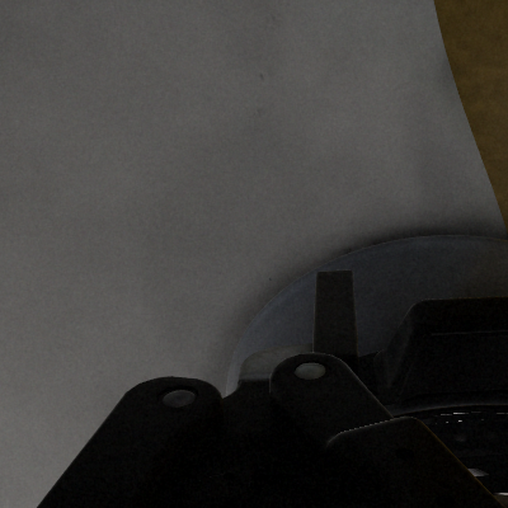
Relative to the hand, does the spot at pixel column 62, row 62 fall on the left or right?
Left!
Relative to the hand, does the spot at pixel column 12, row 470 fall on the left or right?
Left!
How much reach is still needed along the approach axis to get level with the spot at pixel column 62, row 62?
About 31 millimeters, forward only.
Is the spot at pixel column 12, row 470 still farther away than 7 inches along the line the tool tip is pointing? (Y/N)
N.
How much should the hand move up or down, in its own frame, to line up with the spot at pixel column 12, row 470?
Move 99 millimeters down.
